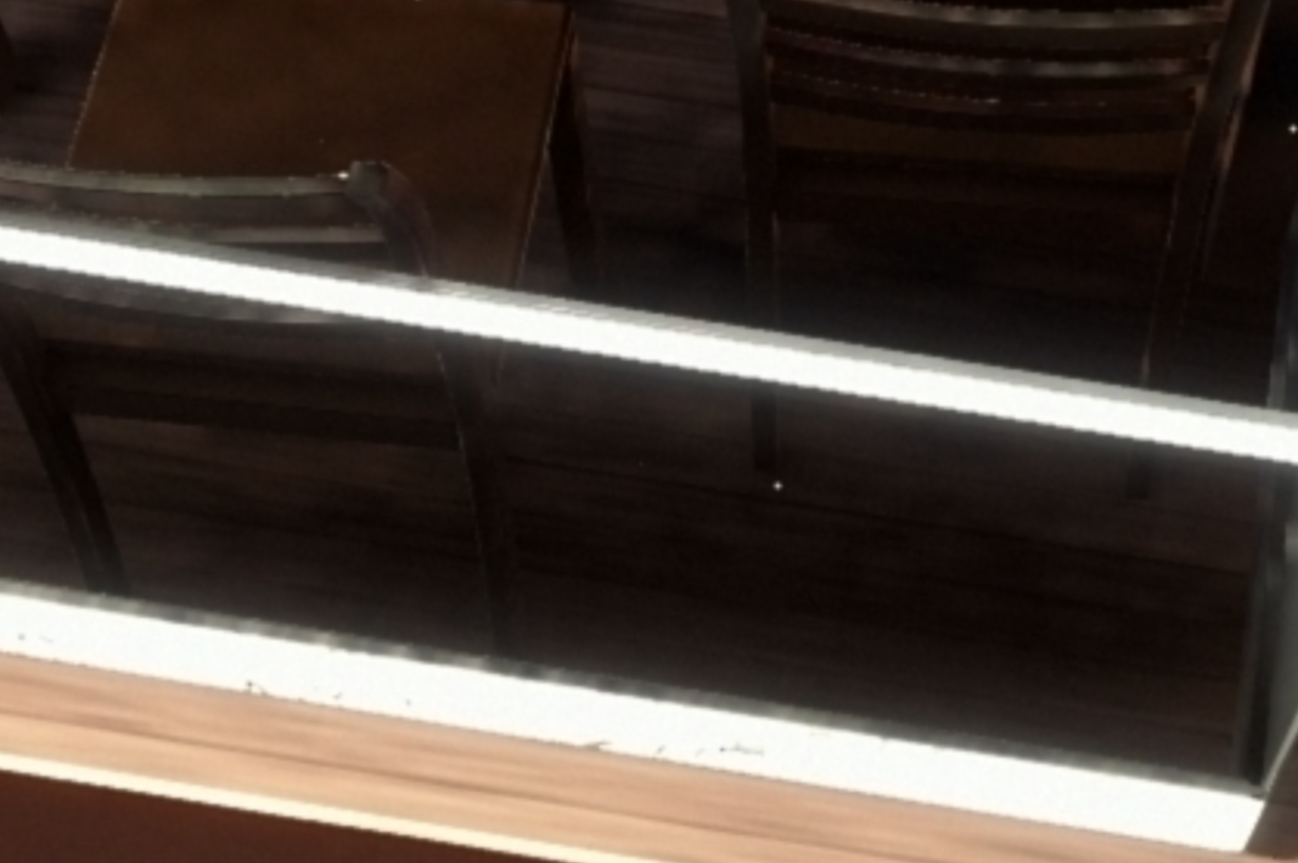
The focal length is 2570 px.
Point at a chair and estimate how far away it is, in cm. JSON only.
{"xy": [855, 79], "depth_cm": 233.6}
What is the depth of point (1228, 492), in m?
2.655
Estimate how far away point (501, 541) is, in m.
2.313
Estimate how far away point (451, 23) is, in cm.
236.0
